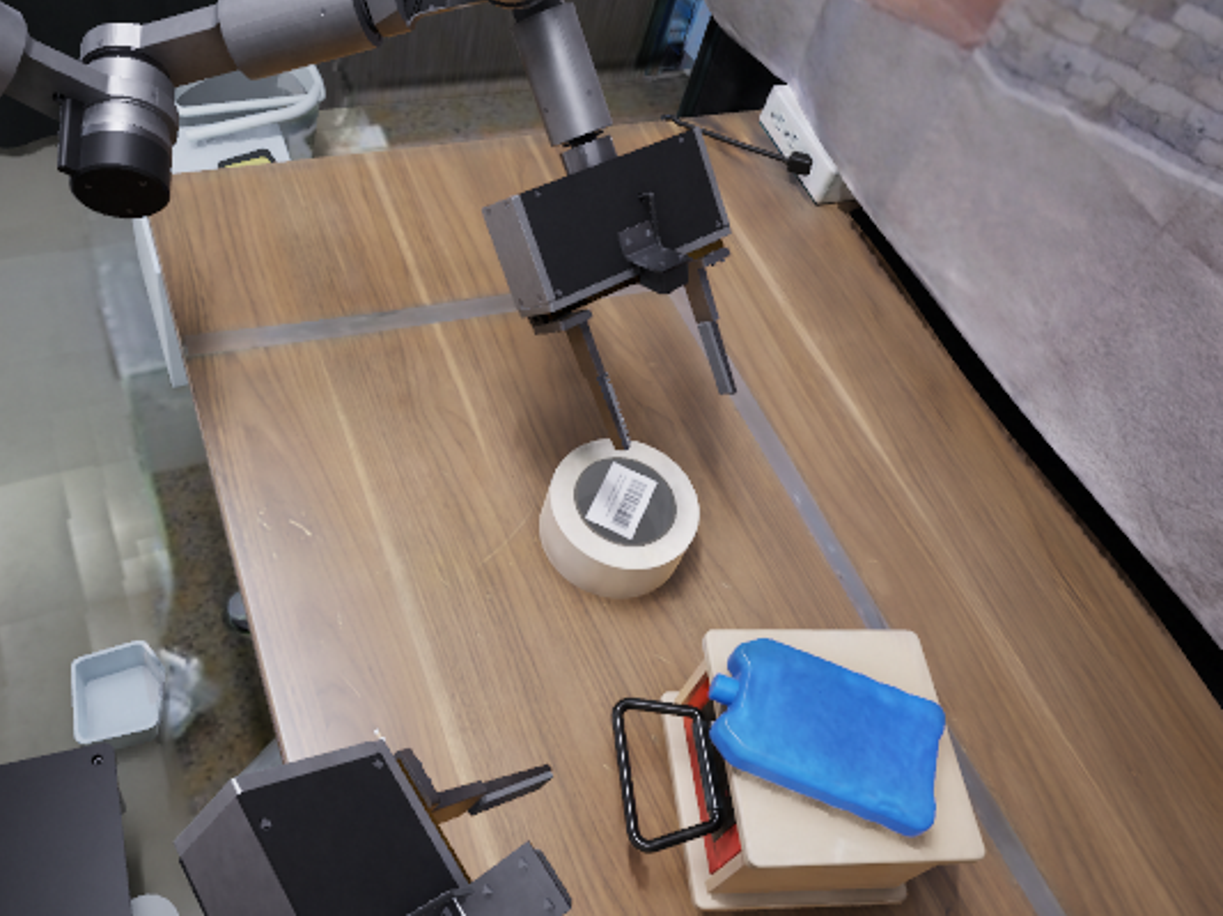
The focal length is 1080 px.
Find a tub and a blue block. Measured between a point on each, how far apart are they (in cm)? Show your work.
Tub: pixel (118, 708), depth ≈ 160.6 cm
Blue block: pixel (836, 735), depth ≈ 64.9 cm
Difference in the image plane ≈ 78.5 cm
Depth difference = 160.6 - 64.9 = 95.7 cm
Total distance = sqrt(difference in the image plane^2 + depth difference^2) = sqrt(78.5^2 + 95.7^2) = 123.8 cm
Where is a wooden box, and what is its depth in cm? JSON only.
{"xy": [827, 859], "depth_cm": 63.3}
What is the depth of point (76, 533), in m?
1.761
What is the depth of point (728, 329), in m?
1.022
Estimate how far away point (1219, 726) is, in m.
0.853
